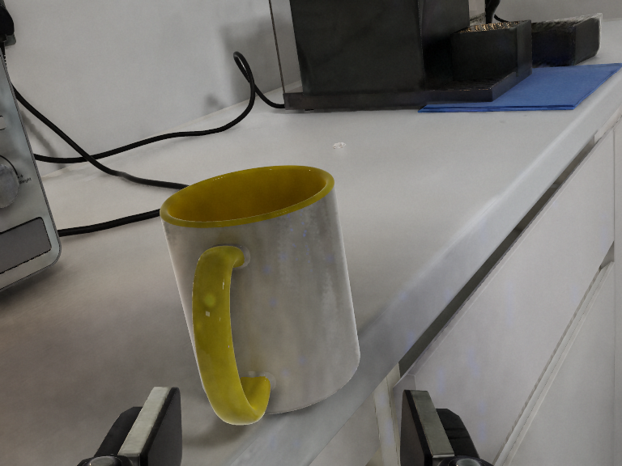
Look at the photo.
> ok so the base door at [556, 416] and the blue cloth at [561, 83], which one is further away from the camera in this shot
The blue cloth
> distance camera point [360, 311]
Roughly 393 mm
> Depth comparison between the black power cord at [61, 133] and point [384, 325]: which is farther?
The black power cord at [61, 133]
